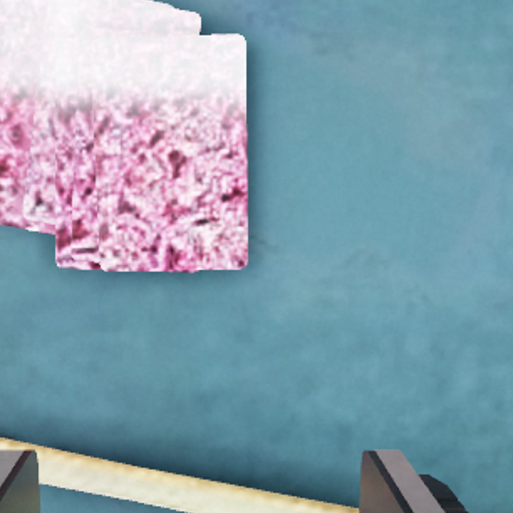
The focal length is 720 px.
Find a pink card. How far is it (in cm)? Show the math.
Location: (148, 193)
Edges: (167, 37), (172, 269)
Apparent size = sqrt((172 - 167)^2 + (269 - 37)^2) = 232 px
Physical size: about 8.5 cm
Depth = focal length * physical size / apparent size = 720 * 8.5 / 232 = 26.4 cm
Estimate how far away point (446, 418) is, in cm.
30.0
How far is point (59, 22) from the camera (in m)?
0.268
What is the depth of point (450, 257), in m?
0.287
